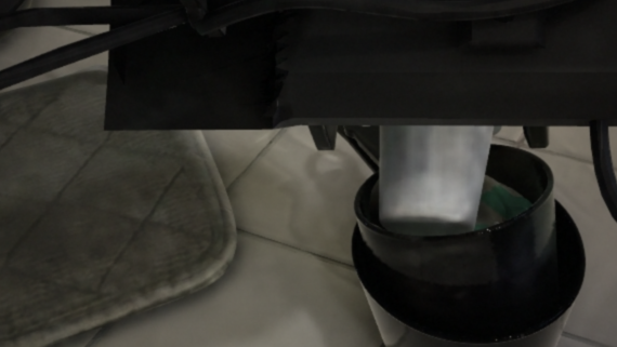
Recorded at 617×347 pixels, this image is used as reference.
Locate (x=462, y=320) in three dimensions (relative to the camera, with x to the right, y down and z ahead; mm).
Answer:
(58, 55, 484)

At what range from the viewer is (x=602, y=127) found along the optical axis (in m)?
0.295

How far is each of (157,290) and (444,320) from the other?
137mm

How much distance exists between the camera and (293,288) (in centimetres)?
56.4

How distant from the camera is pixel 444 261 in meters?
0.471

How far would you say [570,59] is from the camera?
0.950 ft

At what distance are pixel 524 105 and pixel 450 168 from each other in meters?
0.178

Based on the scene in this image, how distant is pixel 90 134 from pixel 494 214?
232mm

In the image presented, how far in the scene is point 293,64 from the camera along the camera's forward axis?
0.304 meters

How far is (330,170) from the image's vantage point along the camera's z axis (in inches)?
24.65

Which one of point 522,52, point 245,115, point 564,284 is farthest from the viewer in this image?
point 564,284

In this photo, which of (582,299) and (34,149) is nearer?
(582,299)

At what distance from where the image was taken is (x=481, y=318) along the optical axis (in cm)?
48.3

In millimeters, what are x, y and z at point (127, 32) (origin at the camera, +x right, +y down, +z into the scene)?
(-42, -32, 297)

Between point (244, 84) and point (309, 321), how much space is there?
0.236m

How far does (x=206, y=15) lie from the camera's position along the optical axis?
0.299 m

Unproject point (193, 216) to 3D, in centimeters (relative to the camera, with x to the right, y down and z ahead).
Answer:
(-5.2, 2.0, 58.6)

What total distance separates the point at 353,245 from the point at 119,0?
19.6 centimetres

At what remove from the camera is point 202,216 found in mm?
587

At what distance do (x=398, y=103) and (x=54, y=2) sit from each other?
1.653ft

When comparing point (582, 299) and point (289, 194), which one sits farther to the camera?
point (289, 194)

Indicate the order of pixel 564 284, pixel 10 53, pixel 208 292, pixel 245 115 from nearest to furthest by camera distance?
pixel 245 115 → pixel 564 284 → pixel 208 292 → pixel 10 53

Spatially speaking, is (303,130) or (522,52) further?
(303,130)
